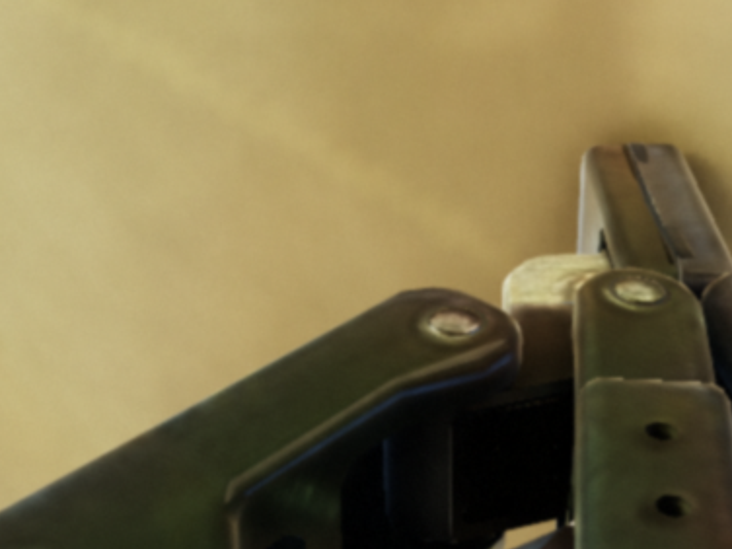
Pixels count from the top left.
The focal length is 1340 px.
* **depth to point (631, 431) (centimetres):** 9.8
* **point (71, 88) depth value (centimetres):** 19.7
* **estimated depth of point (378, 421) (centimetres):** 11.0
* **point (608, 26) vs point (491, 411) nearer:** point (491, 411)
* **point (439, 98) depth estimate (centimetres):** 17.4
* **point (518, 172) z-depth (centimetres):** 17.4
